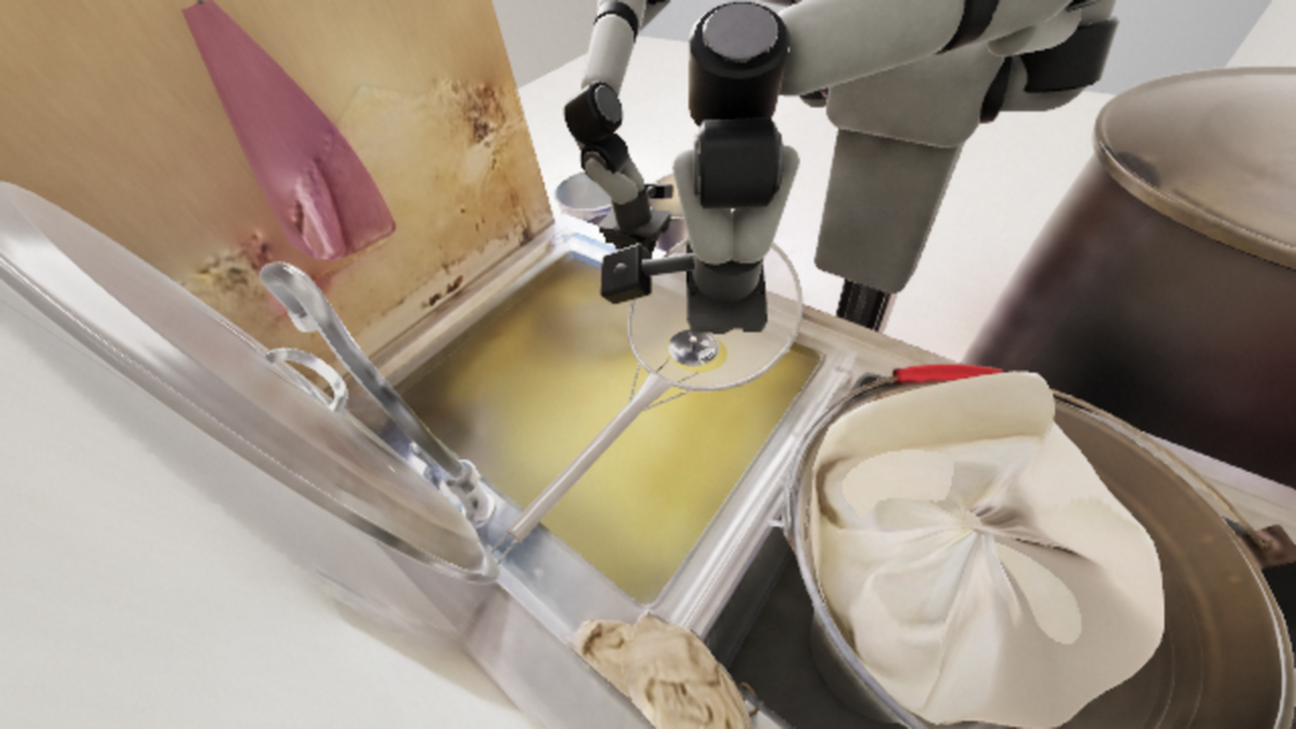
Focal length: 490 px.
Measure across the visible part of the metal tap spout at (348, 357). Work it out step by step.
Actual size: about 21.7 cm
Edge pixels: (271, 263), (433, 461)
Size in the image = sqrt((433 - 271)^2 + (461 - 263)^2) = 256 px
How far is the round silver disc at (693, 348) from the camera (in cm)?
72.5
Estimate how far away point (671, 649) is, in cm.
43.3
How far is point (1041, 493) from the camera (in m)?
0.342
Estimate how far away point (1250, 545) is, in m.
0.354
